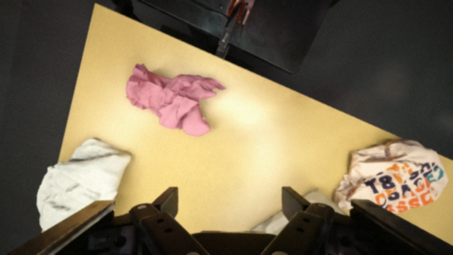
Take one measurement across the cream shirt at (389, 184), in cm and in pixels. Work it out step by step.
Physical size ≈ 17.6 cm
Endpoints: (378, 145), (398, 213)
Size in the image = √((398 - 378)² + (213 - 145)²) = 71 px
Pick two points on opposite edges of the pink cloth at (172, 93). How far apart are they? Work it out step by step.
Physical size ≈ 11.1 cm
Endpoints: (163, 126), (179, 74)
Size in the image = √((179 - 163)² + (126 - 74)²) = 54 px
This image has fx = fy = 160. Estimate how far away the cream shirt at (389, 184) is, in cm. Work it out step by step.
Depth = focal length × physical size / size in the image = 160 × 17.6 / 71 = 39.7 cm
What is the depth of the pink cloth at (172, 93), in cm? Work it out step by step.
Depth = focal length × physical size / size in the image = 160 × 11.1 / 54 = 32.9 cm
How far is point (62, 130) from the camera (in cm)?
107.3
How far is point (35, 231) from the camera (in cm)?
120.0
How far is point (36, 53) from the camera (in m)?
0.975
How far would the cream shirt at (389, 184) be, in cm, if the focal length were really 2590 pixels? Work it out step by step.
Depth = focal length × physical size / size in the image = 2590 × 17.6 / 71 = 642.0 cm
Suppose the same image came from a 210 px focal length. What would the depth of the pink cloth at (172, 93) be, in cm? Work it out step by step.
Depth = focal length × physical size / size in the image = 210 × 11.1 / 54 = 43.2 cm
